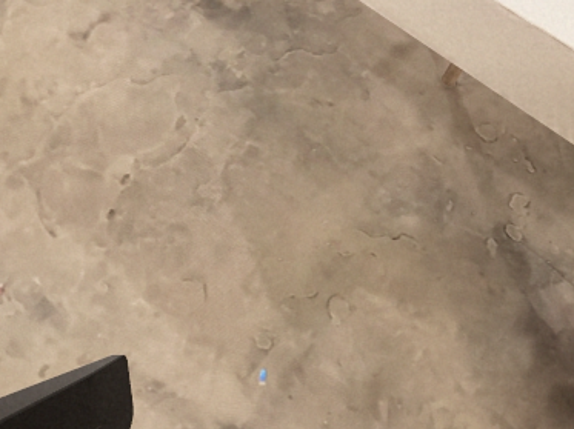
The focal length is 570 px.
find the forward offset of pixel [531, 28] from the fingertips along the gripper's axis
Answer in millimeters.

About 319 mm

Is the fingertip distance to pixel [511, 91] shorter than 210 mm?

No

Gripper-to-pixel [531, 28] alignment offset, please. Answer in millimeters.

Right: 138 mm, up: 62 mm

